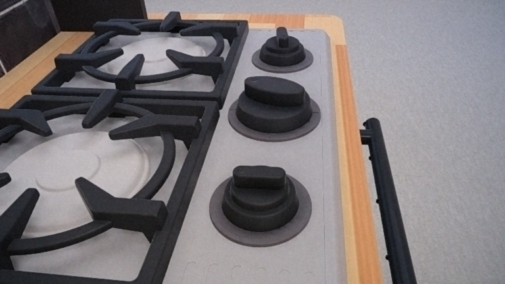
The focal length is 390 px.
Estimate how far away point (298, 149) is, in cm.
21.9
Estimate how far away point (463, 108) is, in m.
1.216
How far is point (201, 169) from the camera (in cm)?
20.9
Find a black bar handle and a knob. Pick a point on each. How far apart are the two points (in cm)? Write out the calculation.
Black bar handle: at (377, 152), depth ≈ 31.8 cm
Knob: at (256, 189), depth ≈ 17.5 cm
Gap across the image ≈ 10.0 cm
Depth gap = 31.8 − 17.5 = 14.3 cm
Total distance = √(gap across the image² + depth gap²) = √(10.0² + 14.3²) = 17.4 cm
